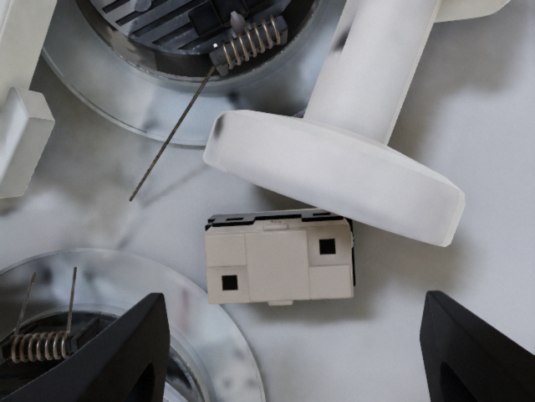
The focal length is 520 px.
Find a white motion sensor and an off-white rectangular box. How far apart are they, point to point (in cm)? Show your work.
White motion sensor: pixel (369, 85), depth ≈ 12.5 cm
Off-white rectangular box: pixel (239, 268), depth ≈ 14.3 cm
Gap across the image ≈ 5.6 cm
Depth gap = 14.3 − 12.5 = 1.8 cm
Straight-line distance = √(gap across the image² + depth gap²) = √(5.6² + 1.8²) = 5.9 cm
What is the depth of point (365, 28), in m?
0.13
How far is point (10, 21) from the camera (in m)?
0.12
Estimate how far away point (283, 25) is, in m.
0.14
